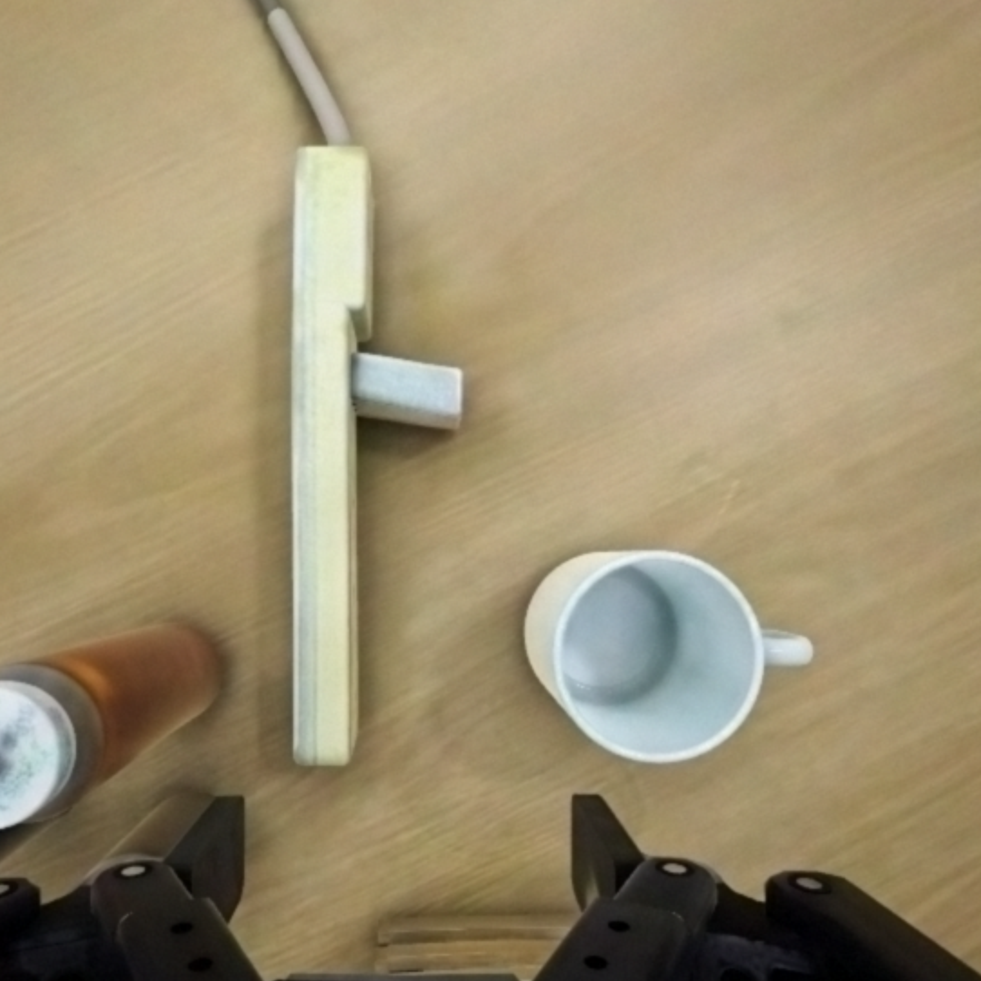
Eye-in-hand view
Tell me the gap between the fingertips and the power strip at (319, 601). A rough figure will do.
15 cm

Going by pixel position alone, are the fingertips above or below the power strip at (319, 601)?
Below

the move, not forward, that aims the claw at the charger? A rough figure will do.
Right: 1 cm, then up: 14 cm

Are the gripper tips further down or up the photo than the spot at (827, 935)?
Up

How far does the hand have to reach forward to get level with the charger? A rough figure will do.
15 cm

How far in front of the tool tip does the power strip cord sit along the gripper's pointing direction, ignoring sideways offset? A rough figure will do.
17 cm

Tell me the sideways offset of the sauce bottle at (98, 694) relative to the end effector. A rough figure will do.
Left: 10 cm

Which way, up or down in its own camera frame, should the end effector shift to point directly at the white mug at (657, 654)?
Up

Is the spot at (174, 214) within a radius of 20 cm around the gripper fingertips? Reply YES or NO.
NO

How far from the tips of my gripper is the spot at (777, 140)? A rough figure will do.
37 cm

